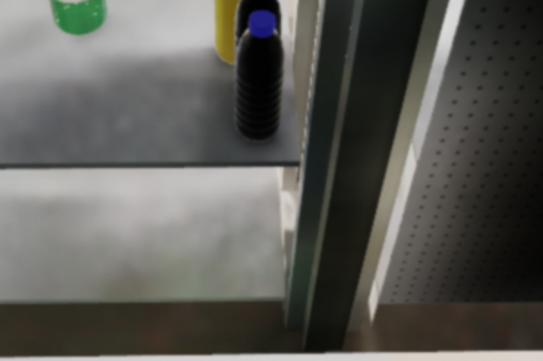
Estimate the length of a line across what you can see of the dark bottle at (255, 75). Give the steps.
Real size ≈ 5.9 cm
Endpoints: (235, 74), (283, 77)
Size in pixels = √((283 − 235)² + (77 − 74)²) = 48 px
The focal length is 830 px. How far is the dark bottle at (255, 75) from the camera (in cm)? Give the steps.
Depth = focal length × real size ÷ size in pixels = 830 × 5.9 ÷ 48 = 102.0 cm
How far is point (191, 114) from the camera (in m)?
1.150
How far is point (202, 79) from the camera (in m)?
1.194
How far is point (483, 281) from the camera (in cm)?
134.0
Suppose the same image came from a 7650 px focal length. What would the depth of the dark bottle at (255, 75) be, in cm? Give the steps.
Depth = focal length × real size ÷ size in pixels = 7650 × 5.9 ÷ 48 = 940.3 cm
